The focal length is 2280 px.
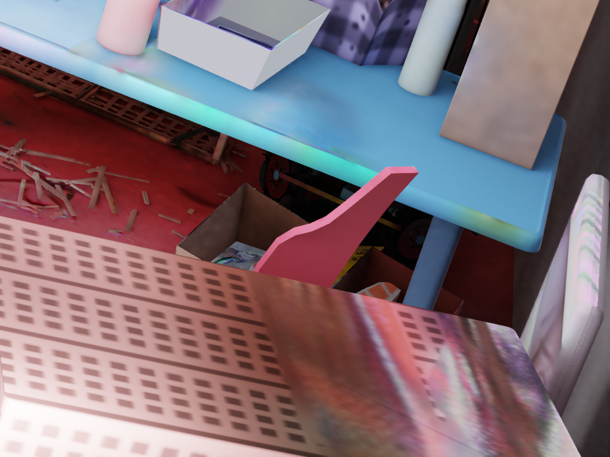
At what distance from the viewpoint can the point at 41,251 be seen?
2.815 m

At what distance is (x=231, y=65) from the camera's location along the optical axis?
12.568ft

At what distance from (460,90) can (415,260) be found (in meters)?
0.733

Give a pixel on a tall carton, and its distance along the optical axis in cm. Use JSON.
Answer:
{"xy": [537, 35], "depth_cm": 382.6}

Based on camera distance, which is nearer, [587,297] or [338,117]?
[587,297]

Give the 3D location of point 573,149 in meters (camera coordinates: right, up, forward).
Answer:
(0.528, 0.156, 4.487)

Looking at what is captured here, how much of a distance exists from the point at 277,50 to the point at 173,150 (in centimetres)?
93.4

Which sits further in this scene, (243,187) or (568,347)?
(243,187)

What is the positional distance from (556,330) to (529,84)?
77.2 centimetres

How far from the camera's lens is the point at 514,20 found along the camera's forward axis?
12.544 feet

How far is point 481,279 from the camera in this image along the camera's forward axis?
15.279ft

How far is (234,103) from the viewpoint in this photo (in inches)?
148.11

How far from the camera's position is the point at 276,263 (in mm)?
3348

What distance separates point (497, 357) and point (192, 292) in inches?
16.61

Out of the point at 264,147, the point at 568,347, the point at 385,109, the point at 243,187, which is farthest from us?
the point at 243,187

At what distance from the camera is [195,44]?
383.9 cm

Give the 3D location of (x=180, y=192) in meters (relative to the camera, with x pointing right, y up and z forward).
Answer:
(-0.249, 0.072, 4.569)

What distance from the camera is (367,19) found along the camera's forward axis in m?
4.063
